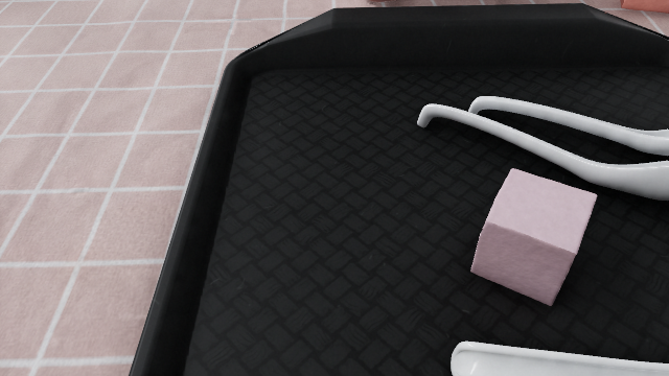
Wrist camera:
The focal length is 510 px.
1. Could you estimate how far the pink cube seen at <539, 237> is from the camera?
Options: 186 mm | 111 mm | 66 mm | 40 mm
186 mm
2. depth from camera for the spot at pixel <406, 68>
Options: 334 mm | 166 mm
334 mm
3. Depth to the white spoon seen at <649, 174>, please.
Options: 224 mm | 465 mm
224 mm
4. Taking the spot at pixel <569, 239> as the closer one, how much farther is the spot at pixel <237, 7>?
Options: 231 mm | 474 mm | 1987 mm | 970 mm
231 mm
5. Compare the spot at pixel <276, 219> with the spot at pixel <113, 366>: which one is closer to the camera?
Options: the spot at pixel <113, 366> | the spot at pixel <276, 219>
the spot at pixel <113, 366>
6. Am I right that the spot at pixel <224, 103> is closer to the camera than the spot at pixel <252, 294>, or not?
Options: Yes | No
No
